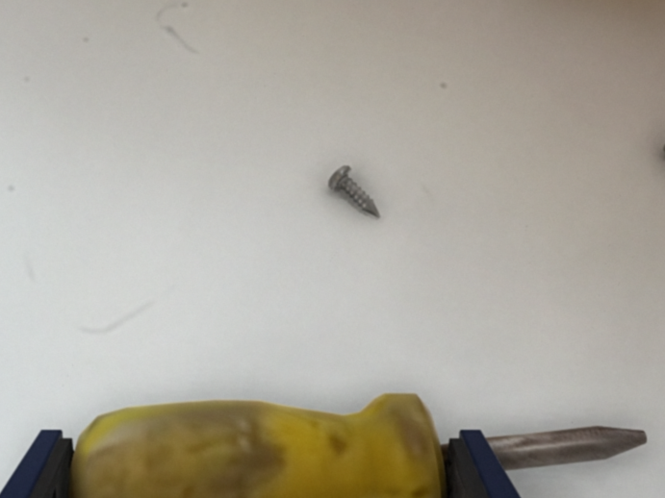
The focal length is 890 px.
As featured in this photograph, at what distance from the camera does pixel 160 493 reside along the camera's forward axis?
14.1cm

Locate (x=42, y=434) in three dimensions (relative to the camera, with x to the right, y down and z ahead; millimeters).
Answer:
(-50, 32, 150)

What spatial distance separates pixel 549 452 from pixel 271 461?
0.05m

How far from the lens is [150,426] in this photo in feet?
0.48

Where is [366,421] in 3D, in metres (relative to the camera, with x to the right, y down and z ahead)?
(0.006, 0.030, 0.155)

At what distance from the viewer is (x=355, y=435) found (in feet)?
0.50

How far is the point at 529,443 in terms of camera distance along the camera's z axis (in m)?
0.16

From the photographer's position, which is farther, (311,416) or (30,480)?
(311,416)

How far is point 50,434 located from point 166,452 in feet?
0.07

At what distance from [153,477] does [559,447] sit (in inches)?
2.83

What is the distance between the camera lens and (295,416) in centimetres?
15.4

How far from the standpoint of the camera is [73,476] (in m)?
0.14

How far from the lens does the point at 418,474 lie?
5.83 inches

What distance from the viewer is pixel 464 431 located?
155 millimetres
